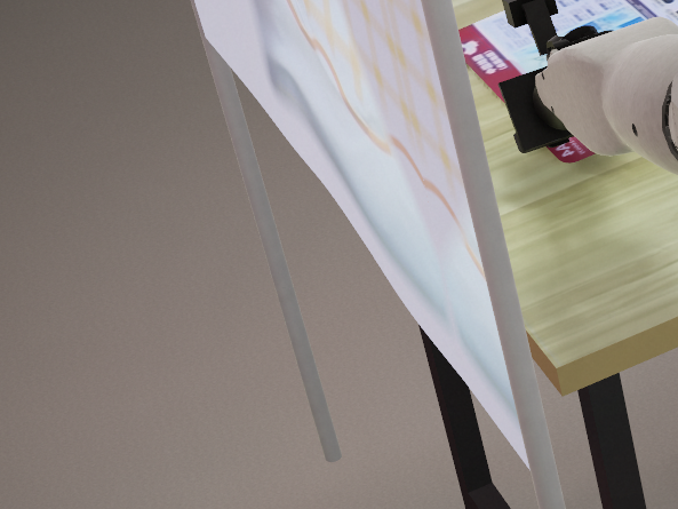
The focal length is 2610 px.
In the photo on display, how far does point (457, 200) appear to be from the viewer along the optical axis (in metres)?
2.092

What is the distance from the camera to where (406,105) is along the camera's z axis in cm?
213.9

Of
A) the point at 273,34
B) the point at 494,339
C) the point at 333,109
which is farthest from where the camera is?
the point at 273,34

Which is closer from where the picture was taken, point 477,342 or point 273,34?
point 477,342

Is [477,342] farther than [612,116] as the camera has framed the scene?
Yes

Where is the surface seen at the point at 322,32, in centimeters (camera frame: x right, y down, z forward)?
(-1.4, -19.9, 234.2)

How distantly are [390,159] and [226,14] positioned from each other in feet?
1.674

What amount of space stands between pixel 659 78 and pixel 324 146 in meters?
0.684

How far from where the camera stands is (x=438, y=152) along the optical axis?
2094 millimetres

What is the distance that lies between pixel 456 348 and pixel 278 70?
0.459 m

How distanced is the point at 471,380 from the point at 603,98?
0.348 meters

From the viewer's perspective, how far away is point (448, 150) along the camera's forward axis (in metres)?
2.060

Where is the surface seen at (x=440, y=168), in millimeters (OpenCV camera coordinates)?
(82, -69, 2107)

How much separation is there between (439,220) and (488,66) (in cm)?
38.2

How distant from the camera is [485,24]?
8.475 feet

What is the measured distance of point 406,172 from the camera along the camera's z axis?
7.301 feet

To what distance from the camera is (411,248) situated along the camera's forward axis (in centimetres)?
230.7

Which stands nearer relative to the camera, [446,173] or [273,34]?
[446,173]

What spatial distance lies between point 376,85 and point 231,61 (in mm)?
600

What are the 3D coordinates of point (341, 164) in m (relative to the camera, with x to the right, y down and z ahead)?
(0.002, -0.086, 2.477)

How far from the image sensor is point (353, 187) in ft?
8.034

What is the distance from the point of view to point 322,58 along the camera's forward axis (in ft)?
7.793

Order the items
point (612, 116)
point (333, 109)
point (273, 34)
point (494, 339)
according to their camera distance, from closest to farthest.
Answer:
point (612, 116) → point (494, 339) → point (333, 109) → point (273, 34)
